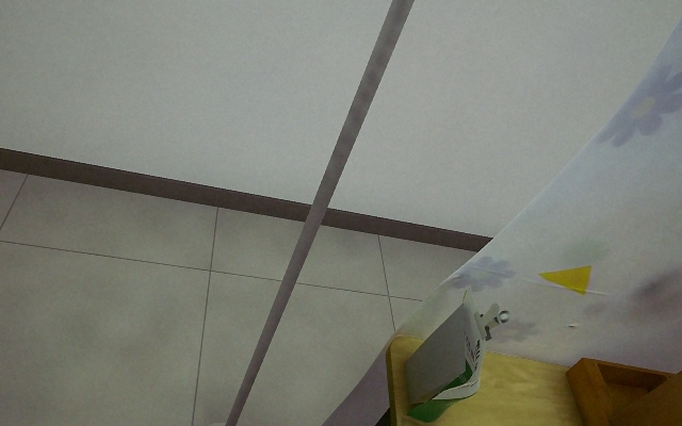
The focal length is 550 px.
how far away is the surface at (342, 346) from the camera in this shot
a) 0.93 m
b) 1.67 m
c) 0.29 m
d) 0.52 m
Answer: b
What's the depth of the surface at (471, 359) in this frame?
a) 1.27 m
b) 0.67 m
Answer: b
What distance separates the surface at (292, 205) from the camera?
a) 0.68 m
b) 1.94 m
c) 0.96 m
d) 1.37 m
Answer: b
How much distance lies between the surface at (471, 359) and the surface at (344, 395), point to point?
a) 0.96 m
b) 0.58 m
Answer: a
